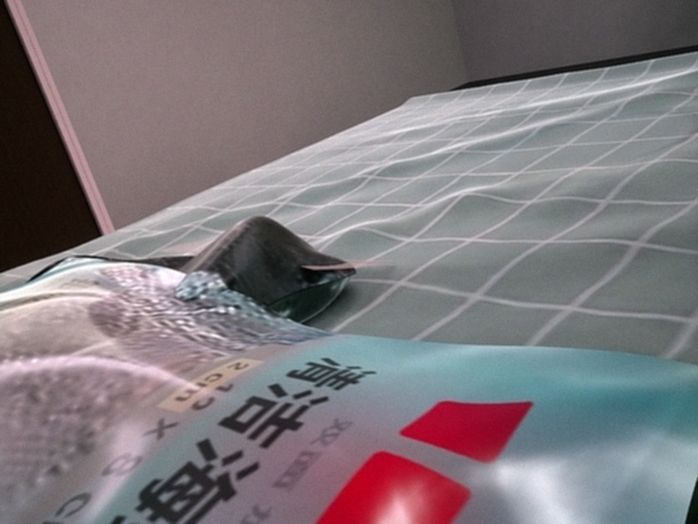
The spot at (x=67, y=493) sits 149 mm from the camera.
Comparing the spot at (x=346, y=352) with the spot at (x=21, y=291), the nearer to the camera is the spot at (x=346, y=352).
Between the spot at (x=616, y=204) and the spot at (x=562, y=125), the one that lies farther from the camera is the spot at (x=562, y=125).
